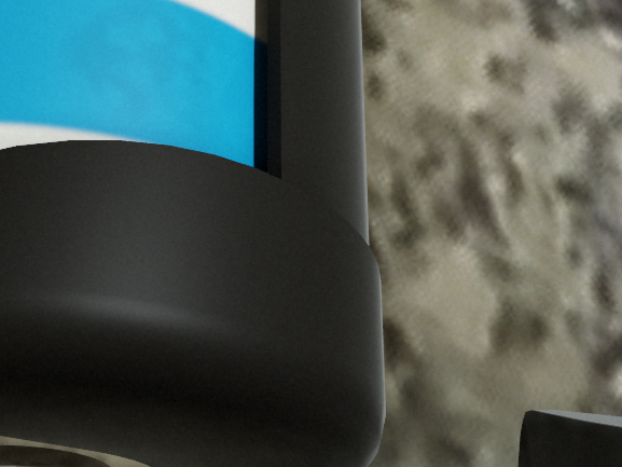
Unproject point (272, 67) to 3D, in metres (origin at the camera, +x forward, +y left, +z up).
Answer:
(0.083, 0.003, 0.011)

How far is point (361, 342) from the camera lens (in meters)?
0.08

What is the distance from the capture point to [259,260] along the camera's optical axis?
0.07 meters

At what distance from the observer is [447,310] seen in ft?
0.52

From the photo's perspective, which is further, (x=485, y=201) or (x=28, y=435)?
(x=485, y=201)

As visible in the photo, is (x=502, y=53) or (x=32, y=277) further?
(x=502, y=53)

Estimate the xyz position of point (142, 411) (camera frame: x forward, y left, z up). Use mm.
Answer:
(72, 10, -11)

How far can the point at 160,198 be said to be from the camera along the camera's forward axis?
0.07 m

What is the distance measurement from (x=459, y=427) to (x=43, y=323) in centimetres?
9.3

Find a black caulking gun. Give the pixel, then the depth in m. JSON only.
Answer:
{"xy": [229, 279], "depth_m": 0.072}

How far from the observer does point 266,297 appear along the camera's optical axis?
73 mm

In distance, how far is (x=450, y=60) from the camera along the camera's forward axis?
17.5 centimetres

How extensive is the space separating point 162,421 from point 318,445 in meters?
0.01

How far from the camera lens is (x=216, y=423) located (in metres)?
0.07

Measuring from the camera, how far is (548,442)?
7.9 centimetres
